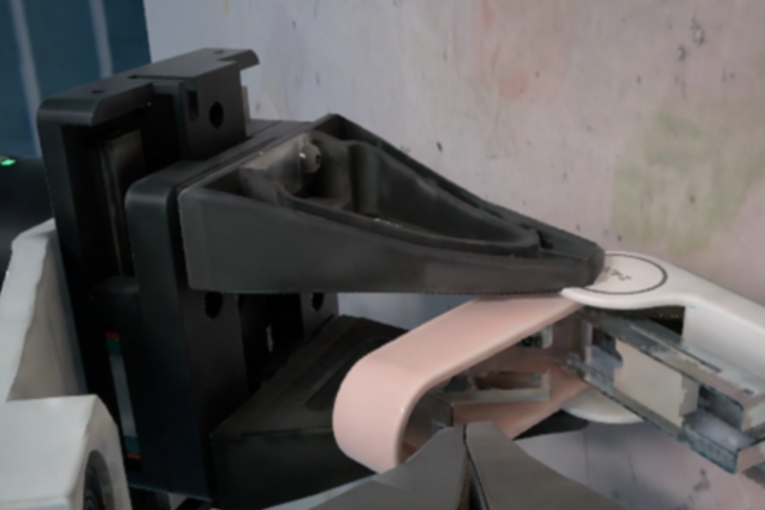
<question>Along the hand's own axes, what displacement gets it to point (x=193, y=265)?
A: 0.05 m left, 0.02 m up, 0.03 m forward
B: 0.05 m right, 0.02 m up, 0.03 m forward
C: 0.05 m right, 0.02 m down, 0.03 m forward
D: 0.05 m left, 0.02 m down, 0.03 m forward</question>
<answer>A</answer>
<question>from the fingertips, is point (x=684, y=490) under 0.1 m away
A: Yes
B: No</question>
<answer>A</answer>
